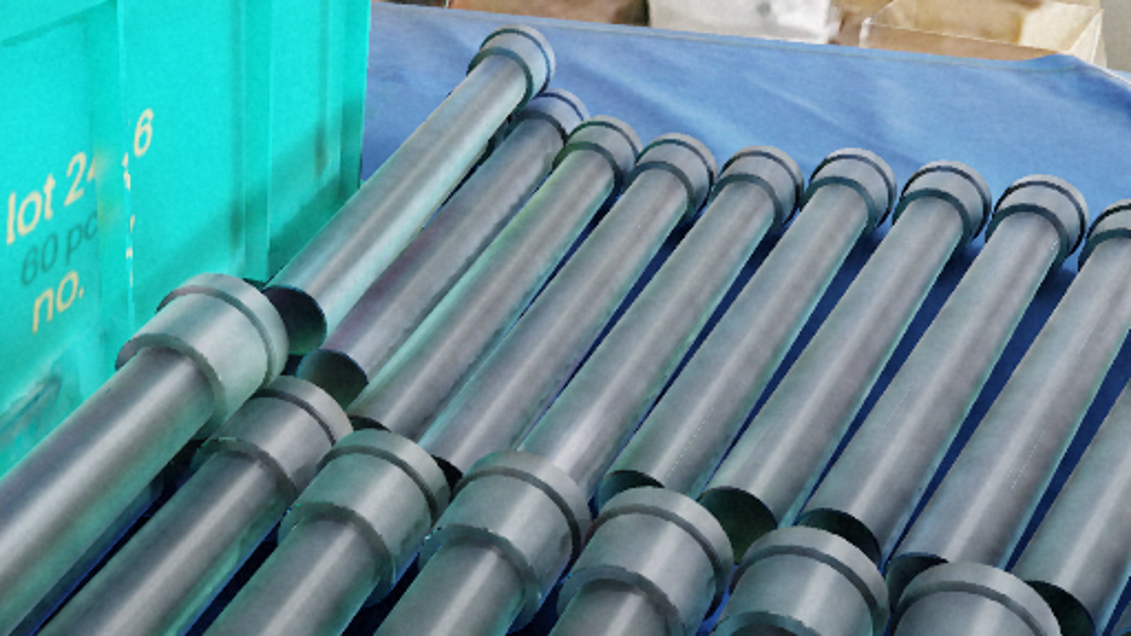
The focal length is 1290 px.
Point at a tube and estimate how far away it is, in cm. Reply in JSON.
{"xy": [358, 248], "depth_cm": 40.2}
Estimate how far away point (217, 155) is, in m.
0.407
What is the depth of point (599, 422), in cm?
35.0
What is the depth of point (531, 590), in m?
0.292
